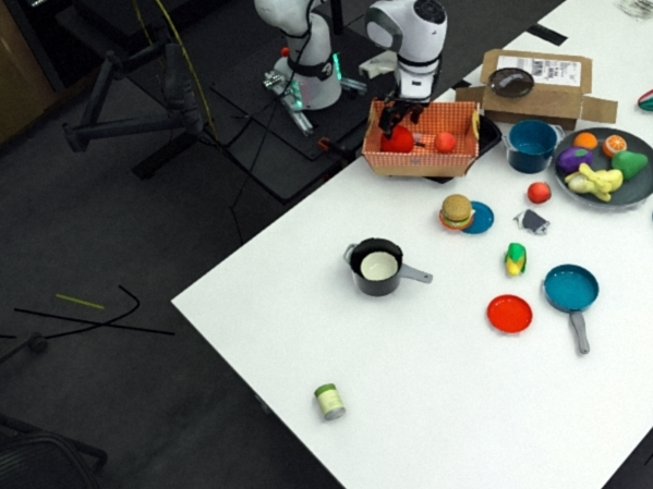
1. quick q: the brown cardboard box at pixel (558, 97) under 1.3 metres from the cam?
no
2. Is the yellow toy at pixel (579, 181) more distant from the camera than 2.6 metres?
no
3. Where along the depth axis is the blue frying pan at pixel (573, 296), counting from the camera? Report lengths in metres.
1.46 metres
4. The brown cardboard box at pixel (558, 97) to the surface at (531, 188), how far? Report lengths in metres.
0.25 metres
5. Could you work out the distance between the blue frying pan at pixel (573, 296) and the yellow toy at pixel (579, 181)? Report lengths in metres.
0.29 metres
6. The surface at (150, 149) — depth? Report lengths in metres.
2.95 metres
